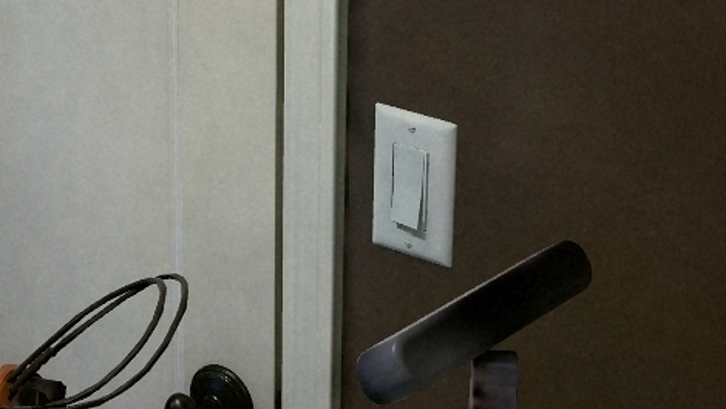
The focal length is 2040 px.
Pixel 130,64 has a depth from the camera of 1.74 m.
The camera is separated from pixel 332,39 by 1.57 m.
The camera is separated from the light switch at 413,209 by 1.58 m.
